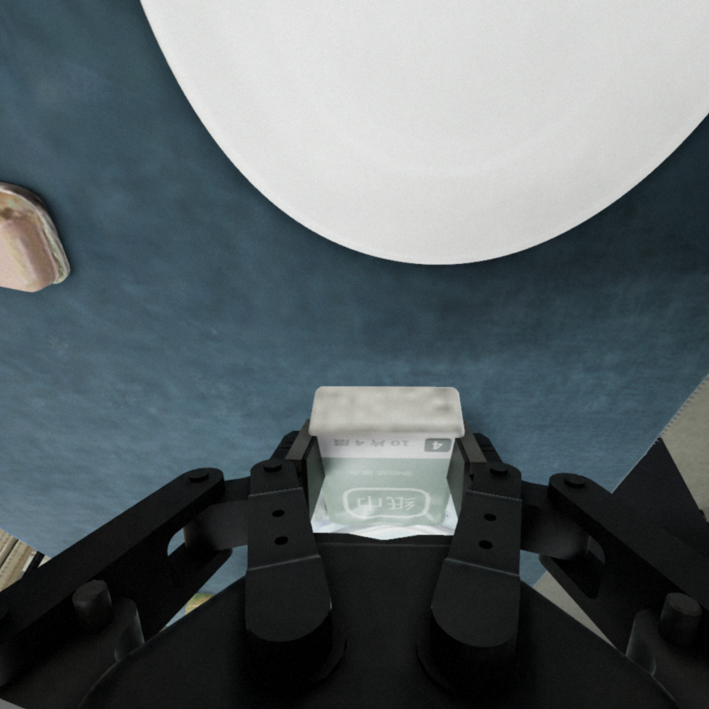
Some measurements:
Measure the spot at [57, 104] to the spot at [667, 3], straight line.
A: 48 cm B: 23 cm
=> B
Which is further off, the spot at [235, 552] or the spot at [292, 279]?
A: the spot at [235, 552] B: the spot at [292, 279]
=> A
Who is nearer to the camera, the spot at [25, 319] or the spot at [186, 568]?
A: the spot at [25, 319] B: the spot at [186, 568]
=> B
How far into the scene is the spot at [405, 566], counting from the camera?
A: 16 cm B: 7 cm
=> B
